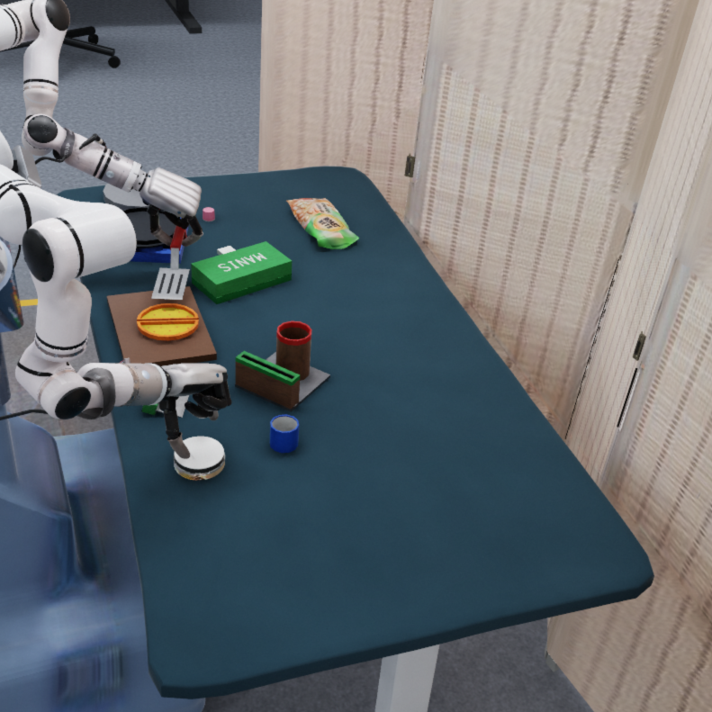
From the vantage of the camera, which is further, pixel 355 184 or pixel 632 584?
pixel 355 184

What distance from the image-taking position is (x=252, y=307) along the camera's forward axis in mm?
1874

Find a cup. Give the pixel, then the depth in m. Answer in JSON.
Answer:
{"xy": [279, 436], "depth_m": 1.519}

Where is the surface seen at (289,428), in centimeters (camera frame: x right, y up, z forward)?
(-10.6, -11.5, 156.0)

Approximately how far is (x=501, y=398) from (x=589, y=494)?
25.8cm

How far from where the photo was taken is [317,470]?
1.511m

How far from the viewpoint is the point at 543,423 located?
1.646 metres

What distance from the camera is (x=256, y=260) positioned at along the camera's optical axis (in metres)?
1.929

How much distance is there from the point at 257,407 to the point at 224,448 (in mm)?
116

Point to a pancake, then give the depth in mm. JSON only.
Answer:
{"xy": [173, 319], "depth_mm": 1776}

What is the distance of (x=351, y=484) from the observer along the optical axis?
1.490 metres

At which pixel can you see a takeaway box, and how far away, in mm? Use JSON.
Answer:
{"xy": [220, 271], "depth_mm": 1886}

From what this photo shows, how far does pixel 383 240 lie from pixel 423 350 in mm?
416

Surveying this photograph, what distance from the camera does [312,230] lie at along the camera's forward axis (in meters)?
2.097

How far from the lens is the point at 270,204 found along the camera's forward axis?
2229 mm

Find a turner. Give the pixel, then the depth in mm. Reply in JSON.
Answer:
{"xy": [164, 284], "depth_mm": 1821}

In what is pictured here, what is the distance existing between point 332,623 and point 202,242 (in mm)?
1028

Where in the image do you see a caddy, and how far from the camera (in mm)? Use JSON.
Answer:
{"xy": [279, 379], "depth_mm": 1599}

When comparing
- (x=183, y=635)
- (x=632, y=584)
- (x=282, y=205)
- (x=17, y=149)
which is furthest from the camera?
(x=282, y=205)

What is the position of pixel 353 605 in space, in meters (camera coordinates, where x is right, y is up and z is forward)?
(-0.004, -0.332, 1.299)

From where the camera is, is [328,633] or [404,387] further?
[404,387]

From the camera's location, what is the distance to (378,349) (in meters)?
1.789
